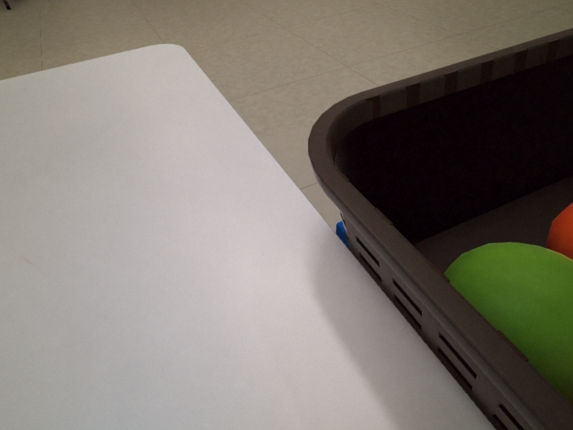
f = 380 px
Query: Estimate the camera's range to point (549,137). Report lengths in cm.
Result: 25.4 centimeters
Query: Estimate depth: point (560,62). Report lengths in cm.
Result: 22.7 centimeters
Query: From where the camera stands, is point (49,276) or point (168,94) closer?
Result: Point (49,276)
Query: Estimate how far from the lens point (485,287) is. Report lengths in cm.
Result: 15.9 centimeters
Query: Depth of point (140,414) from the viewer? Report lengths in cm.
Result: 13.2 centimeters
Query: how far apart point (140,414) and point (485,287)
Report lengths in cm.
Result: 14.3 centimeters
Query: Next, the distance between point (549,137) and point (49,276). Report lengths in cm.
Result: 30.7 centimeters
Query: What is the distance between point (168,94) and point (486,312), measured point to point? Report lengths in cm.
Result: 27.6 centimeters
